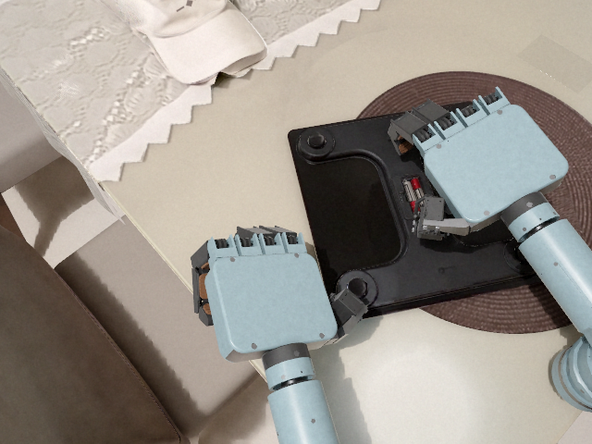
| the clear plastic sheet located at (556, 58) ↔ the spot at pixel (468, 258) distance (inches) | 14.8 |
| deeper object, the spot at pixel (468, 258) vs the clear plastic sheet located at (556, 58) | clear plastic sheet located at (556, 58) |
| the spot at pixel (86, 287) depth (inches) | 38.1 |
| depth reading for the spot at pixel (265, 356) (inches) | 17.4 |
| Euclidean the spot at pixel (426, 123)–the spot at pixel (118, 52) (inches) | 18.8 |
| the spot at pixel (118, 52) distance from viewpoint (inches) | 29.8 |
| distance between the spot at pixel (349, 291) and the spot at pixel (215, 412) (inches) | 21.7 |
| the spot at pixel (215, 412) distance to camera (inches) | 36.5 |
